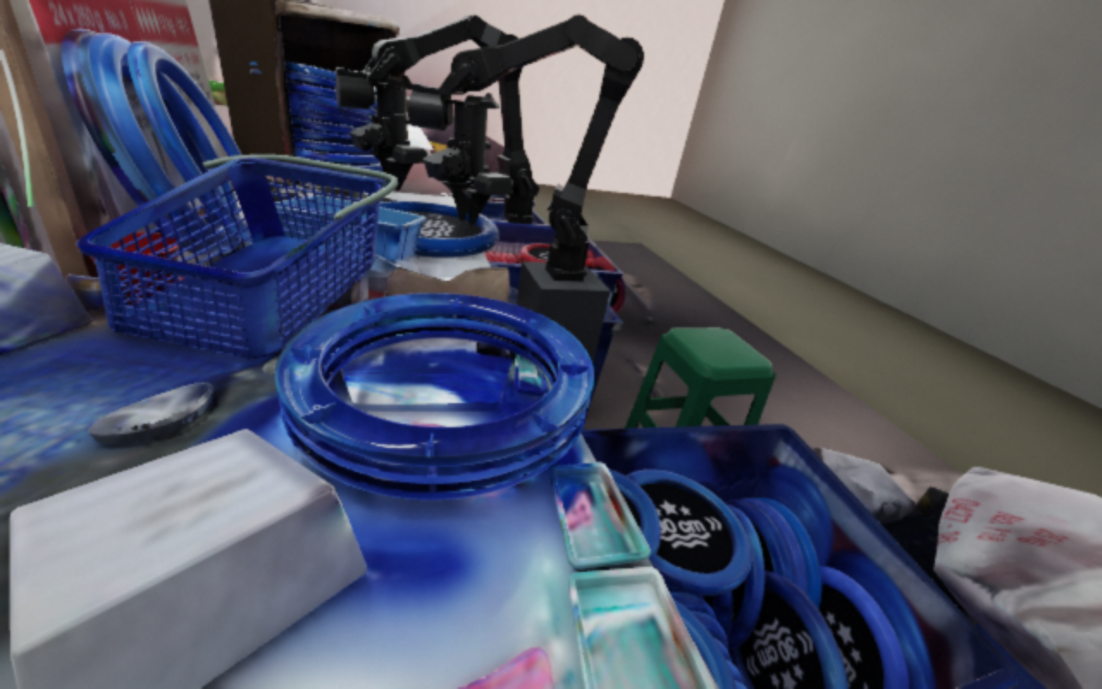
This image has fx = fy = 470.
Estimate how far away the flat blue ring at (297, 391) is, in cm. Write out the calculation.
True size ≈ 30.3 cm
Opposite edges: (275, 379), (594, 379)
Size in the image = 594 − 275 = 319 px
Depth = focal length × true size / size in the image = 470 × 30.3 / 319 = 44.6 cm
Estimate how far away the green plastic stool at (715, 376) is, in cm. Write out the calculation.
True size ≈ 40.1 cm
Opposite edges: (644, 378), (776, 375)
Size in the image = √((776 − 644)² + (378 − 375)²) = 132 px
Depth = focal length × true size / size in the image = 470 × 40.1 / 132 = 142.8 cm
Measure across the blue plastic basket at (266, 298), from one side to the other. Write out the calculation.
True size ≈ 23.9 cm
Opposite edges: (213, 351), (246, 155)
Size in the image = √((246 − 213)² + (351 − 155)²) = 199 px
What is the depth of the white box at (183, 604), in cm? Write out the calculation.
True size ≈ 12.7 cm
Opposite edges: (136, 467), (210, 680)
Size in the image = √((210 − 136)² + (680 − 467)²) = 225 px
Depth = focal length × true size / size in the image = 470 × 12.7 / 225 = 26.5 cm
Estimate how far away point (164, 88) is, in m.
0.724
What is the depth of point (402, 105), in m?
0.956
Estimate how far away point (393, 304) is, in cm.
58.1
